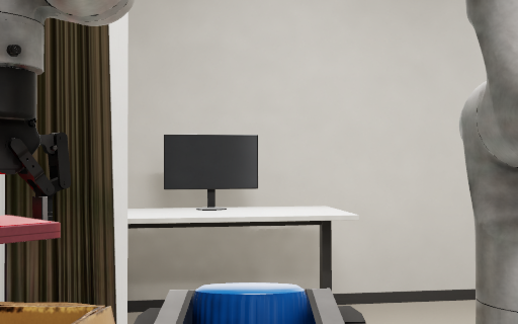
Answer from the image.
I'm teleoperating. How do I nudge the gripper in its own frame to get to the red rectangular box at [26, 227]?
8.2 inches to the left / 2.4 inches down / 14.0 inches forward
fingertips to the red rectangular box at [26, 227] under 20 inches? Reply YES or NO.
YES
